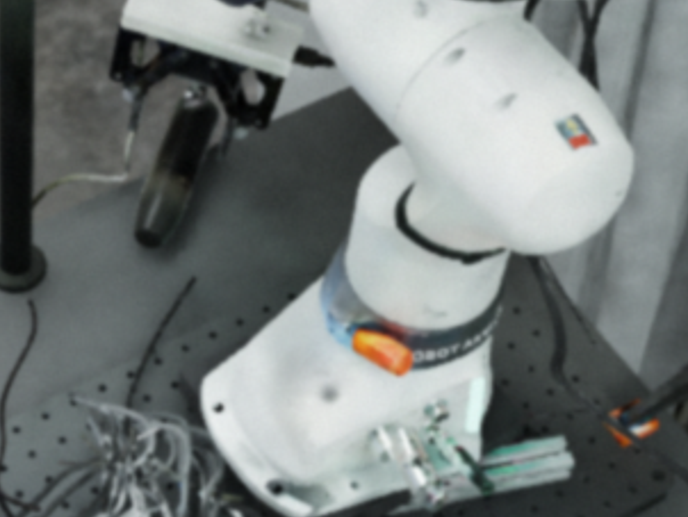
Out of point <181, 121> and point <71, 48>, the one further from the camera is point <71, 48>.
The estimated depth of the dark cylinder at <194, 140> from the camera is 167 centimeters.
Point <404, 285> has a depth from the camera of 134 centimeters.
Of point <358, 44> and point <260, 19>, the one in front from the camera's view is point <358, 44>.
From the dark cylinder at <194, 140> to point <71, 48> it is 128 centimeters.
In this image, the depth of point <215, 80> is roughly 159 centimeters.
